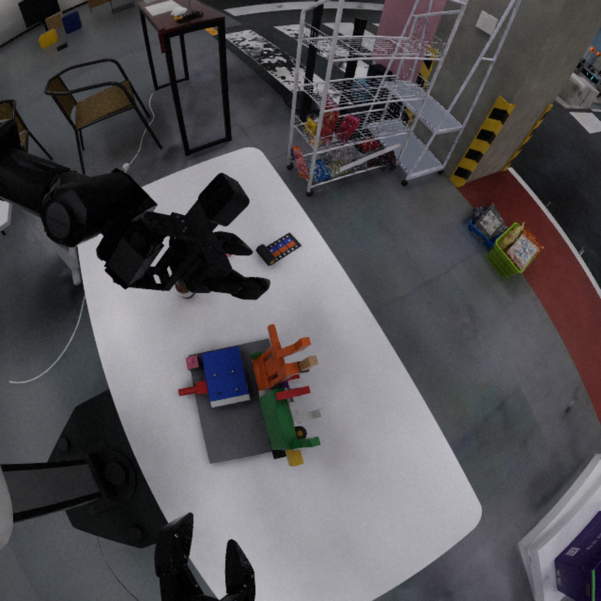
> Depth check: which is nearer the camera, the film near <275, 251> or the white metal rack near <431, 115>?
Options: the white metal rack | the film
the film
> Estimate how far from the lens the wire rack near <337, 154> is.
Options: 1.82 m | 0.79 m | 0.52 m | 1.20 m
1.82 m
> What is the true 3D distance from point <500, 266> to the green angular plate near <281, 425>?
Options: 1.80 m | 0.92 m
1.80 m
